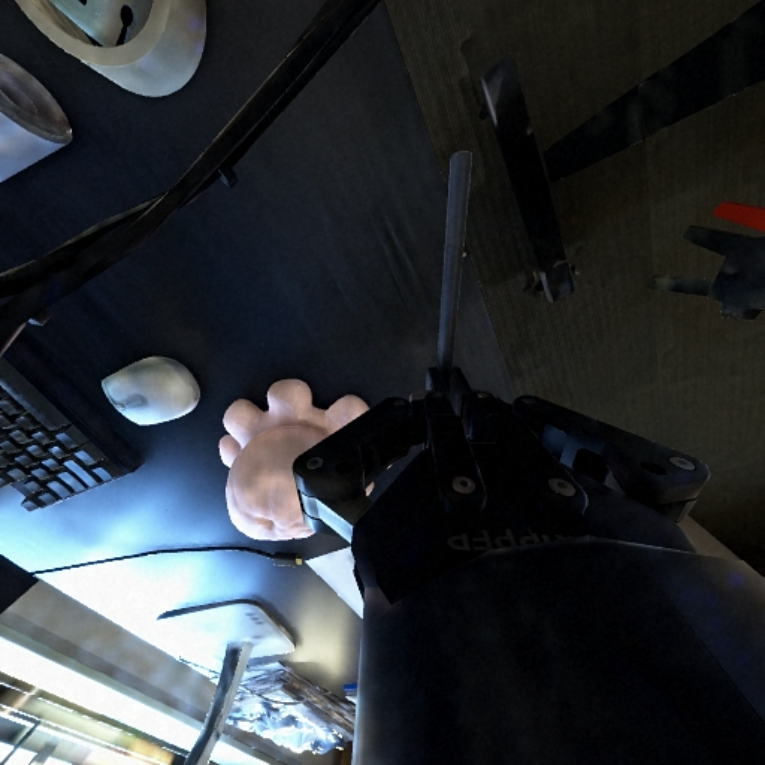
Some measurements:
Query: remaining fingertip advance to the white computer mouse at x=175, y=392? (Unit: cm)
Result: 6.0
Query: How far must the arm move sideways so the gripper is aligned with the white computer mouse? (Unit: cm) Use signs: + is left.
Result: 23.5
